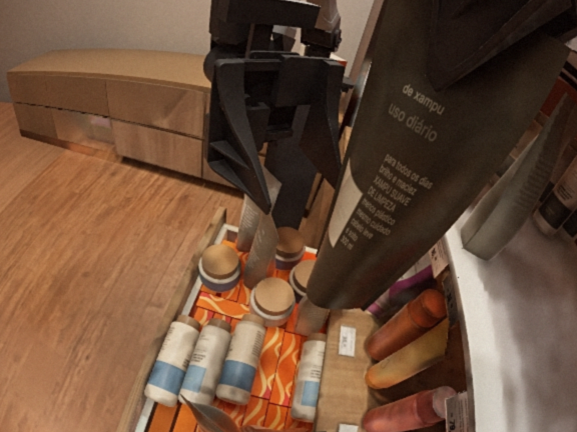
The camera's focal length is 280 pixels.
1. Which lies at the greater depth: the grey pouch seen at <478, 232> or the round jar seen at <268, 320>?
The more distant is the round jar.
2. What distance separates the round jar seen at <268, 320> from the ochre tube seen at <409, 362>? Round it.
I get 27 cm.
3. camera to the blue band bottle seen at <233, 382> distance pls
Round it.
It's about 40 cm away.
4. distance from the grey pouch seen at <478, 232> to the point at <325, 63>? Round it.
I get 24 cm.
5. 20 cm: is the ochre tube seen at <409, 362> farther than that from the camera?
yes
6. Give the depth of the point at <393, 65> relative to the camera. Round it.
13 cm.
